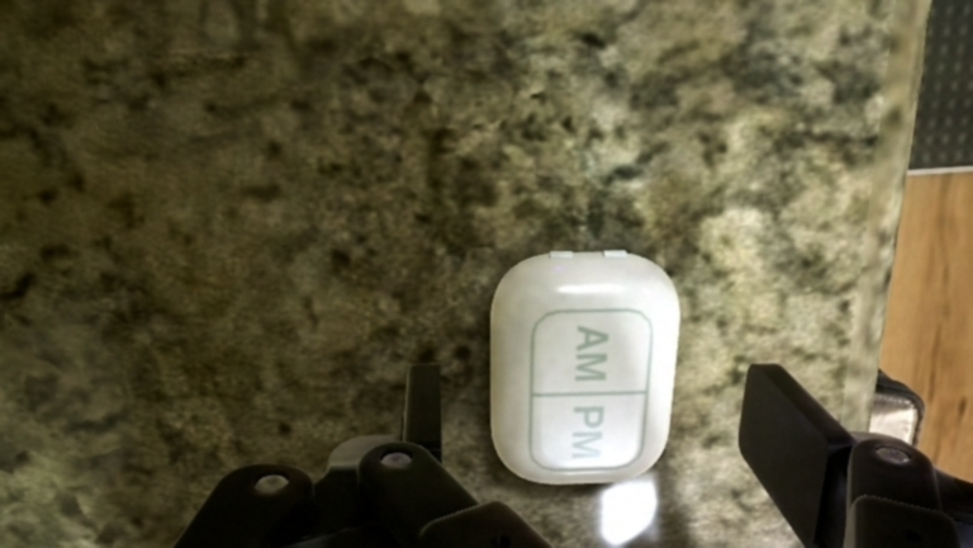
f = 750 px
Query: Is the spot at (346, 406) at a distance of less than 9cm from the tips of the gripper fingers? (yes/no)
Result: Yes.
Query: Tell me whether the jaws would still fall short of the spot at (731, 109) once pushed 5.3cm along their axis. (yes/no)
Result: No.
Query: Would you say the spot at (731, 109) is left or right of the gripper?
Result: Right.
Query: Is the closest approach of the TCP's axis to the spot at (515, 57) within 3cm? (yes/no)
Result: No.
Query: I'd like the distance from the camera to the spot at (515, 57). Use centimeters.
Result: 16.9cm.
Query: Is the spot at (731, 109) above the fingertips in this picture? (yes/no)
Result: Yes.
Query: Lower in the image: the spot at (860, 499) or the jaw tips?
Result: The spot at (860, 499).
